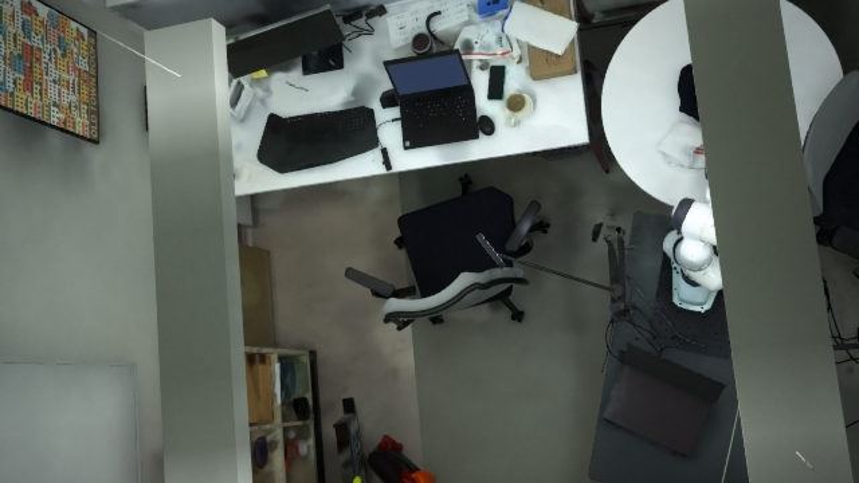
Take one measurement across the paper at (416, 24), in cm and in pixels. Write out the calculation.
Actual span ≈ 35.2 cm
Endpoints: (389, 33), (466, 9)
Span in the image = √((466 − 389)² + (33 − 9)²) = 81 px
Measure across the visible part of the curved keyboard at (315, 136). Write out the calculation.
Actual span ≈ 23.9 cm
Endpoints: (314, 112), (318, 166)
Span in the image = √((318 − 314)² + (166 − 112)²) = 54 px
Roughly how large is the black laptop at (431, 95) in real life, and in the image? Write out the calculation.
Actual span ≈ 38.3 cm
Endpoints: (424, 53), (440, 144)
Span in the image = √((440 − 424)² + (144 − 53)²) = 92 px
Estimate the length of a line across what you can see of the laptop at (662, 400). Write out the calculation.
Actual span ≈ 34.4 cm
Endpoints: (616, 379), (704, 419)
Span in the image = √((704 − 616)² + (419 − 379)²) = 97 px
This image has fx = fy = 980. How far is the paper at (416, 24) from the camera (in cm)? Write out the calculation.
Depth = focal length × actual span ÷ span in the image = 980 × 35.2 ÷ 81 = 425.9 cm
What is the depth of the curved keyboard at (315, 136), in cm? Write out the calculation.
Depth = focal length × actual span ÷ span in the image = 980 × 23.9 ÷ 54 = 433.7 cm
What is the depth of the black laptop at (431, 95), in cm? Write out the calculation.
Depth = focal length × actual span ÷ span in the image = 980 × 38.3 ÷ 92 = 408.0 cm
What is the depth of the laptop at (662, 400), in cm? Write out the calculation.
Depth = focal length × actual span ÷ span in the image = 980 × 34.4 ÷ 97 = 347.5 cm
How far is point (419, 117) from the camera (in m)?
4.16
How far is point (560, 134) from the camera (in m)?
4.00
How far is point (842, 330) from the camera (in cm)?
429.0
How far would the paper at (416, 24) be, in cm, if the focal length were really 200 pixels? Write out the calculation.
Depth = focal length × actual span ÷ span in the image = 200 × 35.2 ÷ 81 = 86.9 cm
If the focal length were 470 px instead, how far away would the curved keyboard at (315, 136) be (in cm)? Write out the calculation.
Depth = focal length × actual span ÷ span in the image = 470 × 23.9 ÷ 54 = 208.0 cm
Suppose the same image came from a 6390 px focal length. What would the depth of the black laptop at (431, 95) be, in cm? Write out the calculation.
Depth = focal length × actual span ÷ span in the image = 6390 × 38.3 ÷ 92 = 2660.2 cm
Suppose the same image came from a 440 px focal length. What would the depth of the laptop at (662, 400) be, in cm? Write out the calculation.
Depth = focal length × actual span ÷ span in the image = 440 × 34.4 ÷ 97 = 156.0 cm
